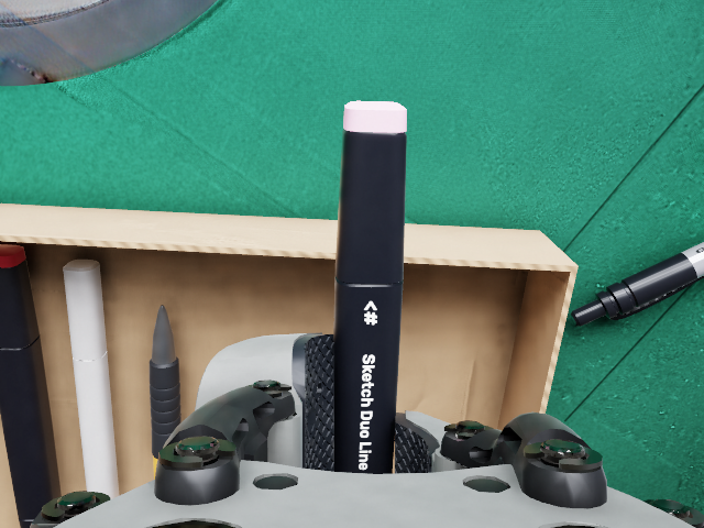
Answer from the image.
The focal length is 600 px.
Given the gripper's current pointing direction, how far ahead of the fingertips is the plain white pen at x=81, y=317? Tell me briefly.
7 centimeters in the pointing direction.
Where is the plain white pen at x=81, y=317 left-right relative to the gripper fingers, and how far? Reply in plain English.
For the plain white pen at x=81, y=317: 10 centimeters to the left.
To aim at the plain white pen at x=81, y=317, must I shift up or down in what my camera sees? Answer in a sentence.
The gripper should go up.
